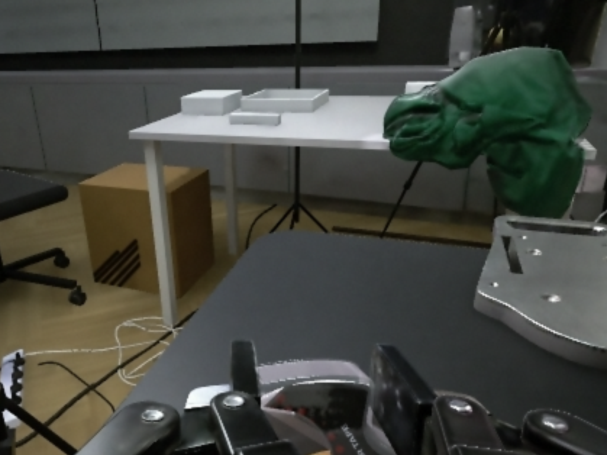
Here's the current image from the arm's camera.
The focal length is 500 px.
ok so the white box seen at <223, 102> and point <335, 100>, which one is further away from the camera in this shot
I'd go with point <335, 100>.
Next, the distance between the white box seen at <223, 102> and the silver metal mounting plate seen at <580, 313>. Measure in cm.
The distance is about 141 centimetres.
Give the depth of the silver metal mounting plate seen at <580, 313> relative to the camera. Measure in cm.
Depth: 46 centimetres.
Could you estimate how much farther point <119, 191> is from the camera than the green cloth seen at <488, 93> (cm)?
Depth difference is 60 centimetres.
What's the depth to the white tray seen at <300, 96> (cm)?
The depth is 195 centimetres.
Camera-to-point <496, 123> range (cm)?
118 centimetres.
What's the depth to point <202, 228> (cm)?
It's roughly 206 centimetres from the lens.
